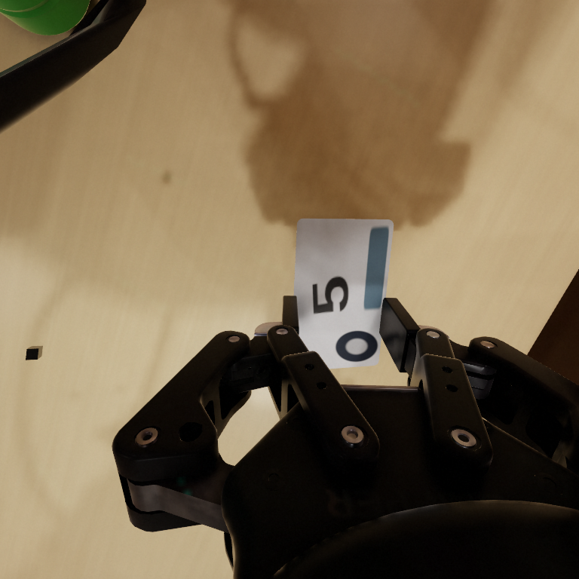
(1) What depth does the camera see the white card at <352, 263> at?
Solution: 6.3 inches.
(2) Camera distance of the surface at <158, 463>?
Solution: 2.8 inches.
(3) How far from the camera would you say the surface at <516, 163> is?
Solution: 8.4 inches.
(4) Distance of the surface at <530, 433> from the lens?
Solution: 4.0 inches.
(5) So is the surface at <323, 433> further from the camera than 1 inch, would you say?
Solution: Yes.
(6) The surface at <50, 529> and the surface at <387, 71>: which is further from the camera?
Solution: The surface at <50, 529>.
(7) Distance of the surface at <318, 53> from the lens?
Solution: 7.9 inches.
